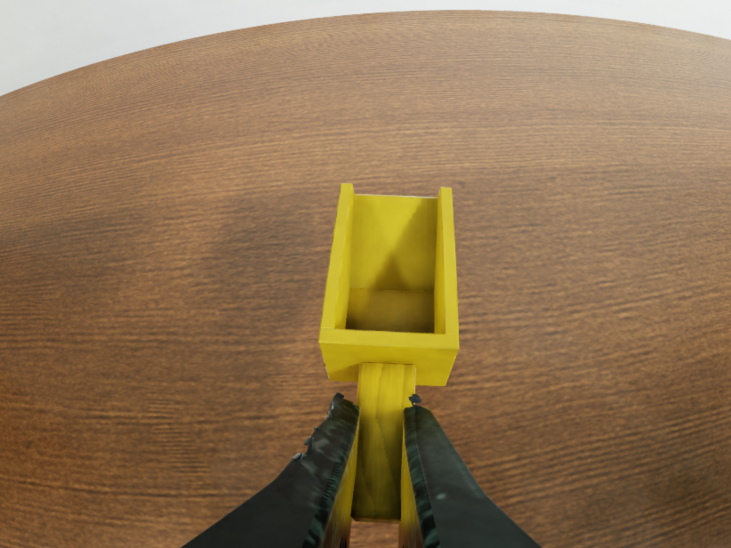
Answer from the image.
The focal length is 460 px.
Checking: how far is the yellow scoop at x=411, y=248 from my camera right now, in meters?
0.118 metres

In terms of depth, which comes first from the camera: the spot at x=112, y=89 or the spot at x=638, y=322?
the spot at x=638, y=322

Straight-line distance, the yellow scoop at x=411, y=248 to the spot at x=638, y=322, in meters?
0.112 metres

Which is the far one, the spot at x=516, y=348 or the spot at x=274, y=490?
the spot at x=516, y=348

For this image, determine the depth of the spot at x=452, y=516. Use meters.
0.052 metres

